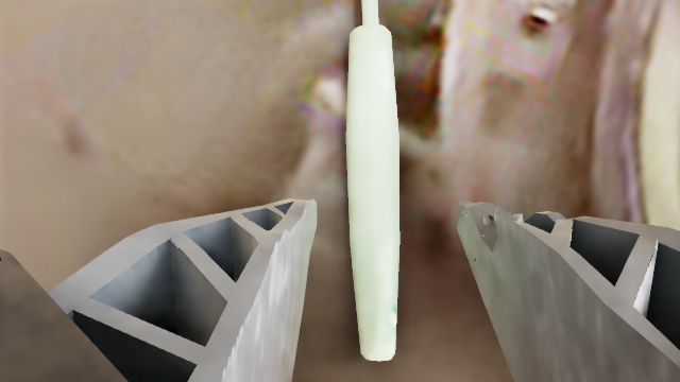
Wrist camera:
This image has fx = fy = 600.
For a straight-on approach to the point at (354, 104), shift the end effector 0.5cm left and 1.5cm up.
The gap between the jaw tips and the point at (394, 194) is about 1.3cm.
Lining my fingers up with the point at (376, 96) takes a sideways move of 0.1cm left.
